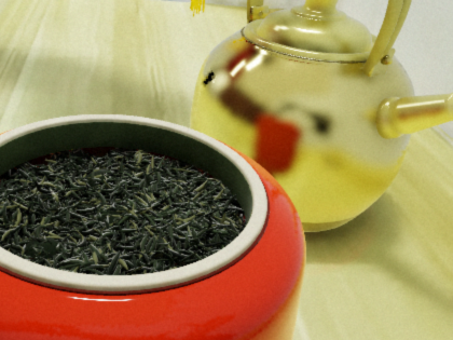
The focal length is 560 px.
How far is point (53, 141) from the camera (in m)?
0.204
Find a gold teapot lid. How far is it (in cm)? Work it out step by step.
Position in the image: (310, 34)
Edge pixels: (247, 24), (369, 32)
Span in pixels = √((369 − 247)² + (32 − 24)²) = 122 px
Actual span ≈ 7.0 cm
Depth = focal length × actual span / span in pixels = 560 × 7.0 / 122 = 32.1 cm
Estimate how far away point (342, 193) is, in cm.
29.7
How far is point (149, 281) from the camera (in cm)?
13.3
